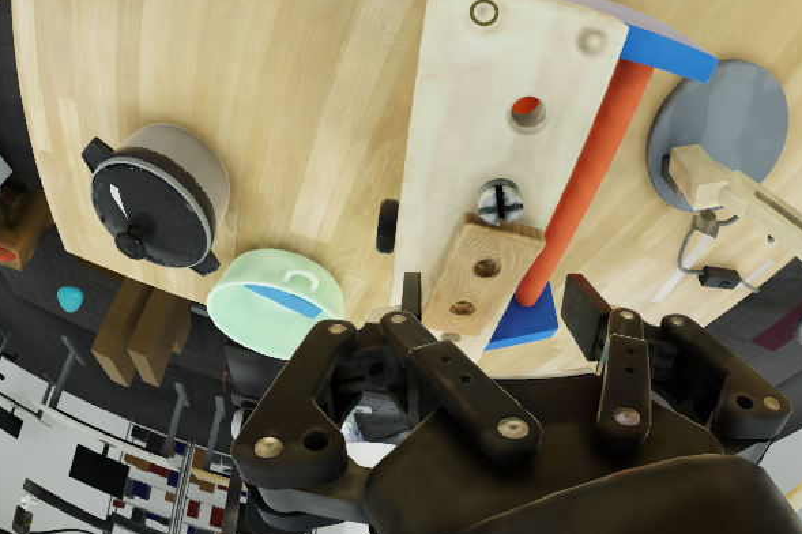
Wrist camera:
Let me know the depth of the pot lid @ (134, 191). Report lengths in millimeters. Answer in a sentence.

Seen from the camera, the pot lid @ (134, 191) lies at a depth of 229 millimeters.

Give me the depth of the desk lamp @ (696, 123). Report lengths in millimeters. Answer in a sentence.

The desk lamp @ (696, 123) has a depth from the camera of 238 millimeters.

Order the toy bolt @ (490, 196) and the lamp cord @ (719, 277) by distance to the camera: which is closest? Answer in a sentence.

Looking at the toy bolt @ (490, 196) and the lamp cord @ (719, 277), the camera sits closer to the toy bolt.

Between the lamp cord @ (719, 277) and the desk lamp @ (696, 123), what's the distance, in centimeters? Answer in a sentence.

The real-world distance between the lamp cord @ (719, 277) and the desk lamp @ (696, 123) is approximately 21.9 centimeters.

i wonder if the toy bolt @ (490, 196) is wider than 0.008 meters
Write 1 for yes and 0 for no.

1

